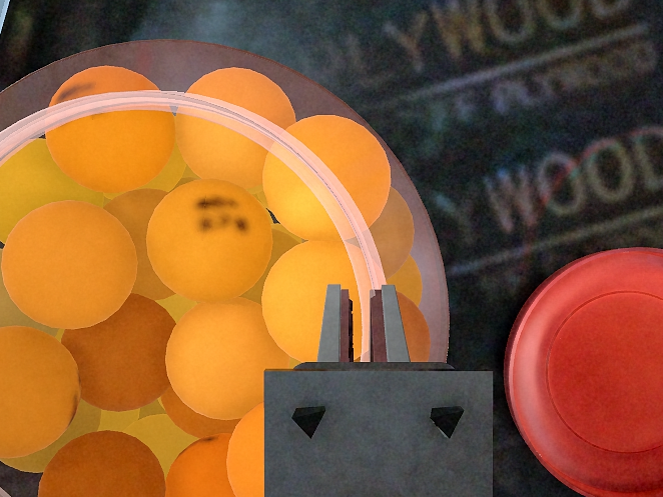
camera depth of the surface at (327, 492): 4 in
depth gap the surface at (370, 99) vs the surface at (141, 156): 7 in
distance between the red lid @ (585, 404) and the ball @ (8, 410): 11 in
